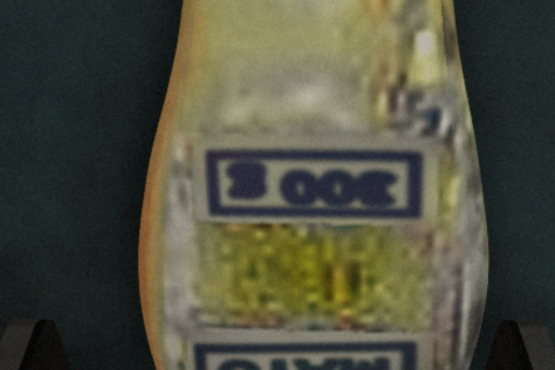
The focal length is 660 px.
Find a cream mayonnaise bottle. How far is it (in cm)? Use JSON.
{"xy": [344, 249], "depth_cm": 12.4}
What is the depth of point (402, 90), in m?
0.114
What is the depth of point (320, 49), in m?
0.110
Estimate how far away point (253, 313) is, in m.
0.129
